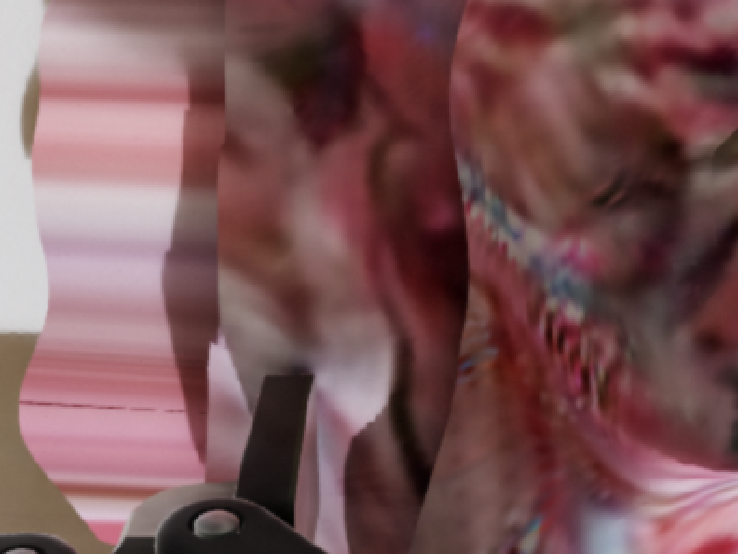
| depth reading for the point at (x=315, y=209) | 16 centimetres |
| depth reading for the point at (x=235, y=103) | 16 centimetres |
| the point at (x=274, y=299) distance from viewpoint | 16 centimetres |
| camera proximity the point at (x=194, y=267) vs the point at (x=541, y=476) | the point at (x=541, y=476) |
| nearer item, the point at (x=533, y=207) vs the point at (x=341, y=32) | the point at (x=533, y=207) |
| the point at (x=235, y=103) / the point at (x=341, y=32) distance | 2 centimetres |
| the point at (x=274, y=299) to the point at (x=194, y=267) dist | 6 centimetres |
